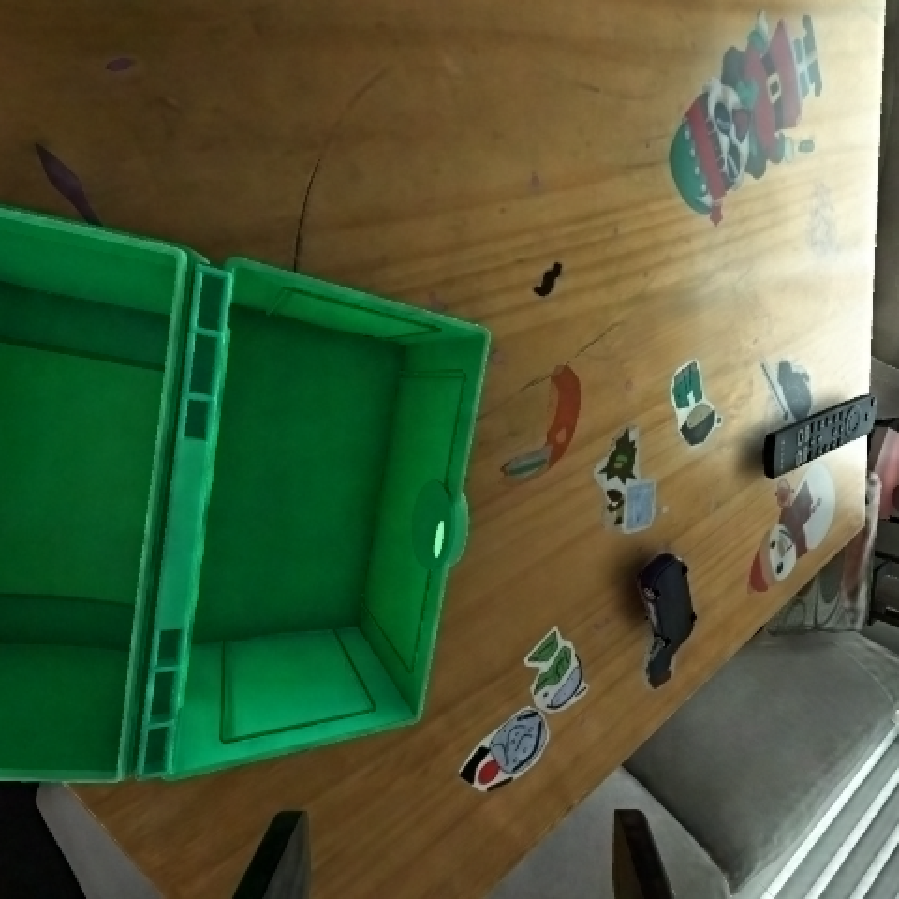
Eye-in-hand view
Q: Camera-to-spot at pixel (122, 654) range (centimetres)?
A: Roughly 15.4 centimeters.
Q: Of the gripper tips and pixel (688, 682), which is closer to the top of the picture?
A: Pixel (688, 682) is nearer the top of the picture than the gripper tips.
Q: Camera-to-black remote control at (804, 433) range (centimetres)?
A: Roughly 37.1 centimeters.
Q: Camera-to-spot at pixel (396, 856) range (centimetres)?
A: Roughly 25.2 centimeters.
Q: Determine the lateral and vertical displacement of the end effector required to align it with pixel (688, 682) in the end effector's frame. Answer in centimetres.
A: The gripper should go 16.0 centimeters right and 12.1 centimeters down.
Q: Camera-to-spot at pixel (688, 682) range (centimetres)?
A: Roughly 37.6 centimeters.
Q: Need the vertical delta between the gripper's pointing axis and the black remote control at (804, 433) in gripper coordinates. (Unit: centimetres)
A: I'd say 7.4 centimeters up.
